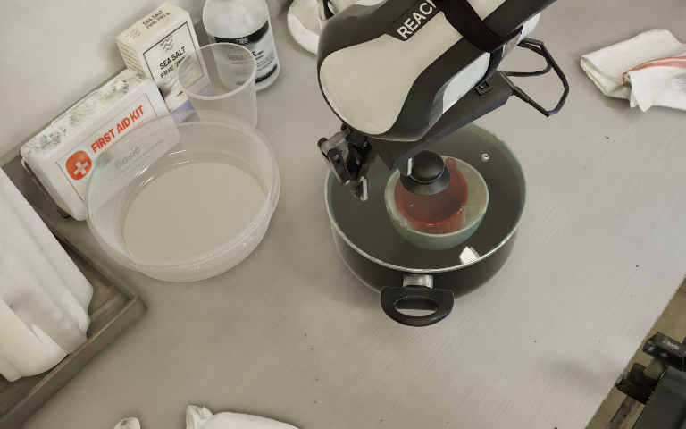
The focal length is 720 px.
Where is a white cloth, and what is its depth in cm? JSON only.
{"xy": [654, 71], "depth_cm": 102.9}
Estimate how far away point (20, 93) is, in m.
0.96
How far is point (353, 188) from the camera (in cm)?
76.0
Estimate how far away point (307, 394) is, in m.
0.85
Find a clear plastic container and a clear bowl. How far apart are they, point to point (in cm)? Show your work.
Clear plastic container: pixel (204, 71), depth ≈ 109.4 cm
Clear bowl: pixel (156, 188), depth ≈ 103.2 cm
Difference in the image plane ≈ 18.8 cm
Depth difference = 109.4 - 103.2 = 6.2 cm
Distance = √(difference in the image plane² + depth difference²) = √(18.8² + 6.2²) = 19.8 cm
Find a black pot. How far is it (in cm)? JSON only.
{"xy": [455, 286], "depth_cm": 84.9}
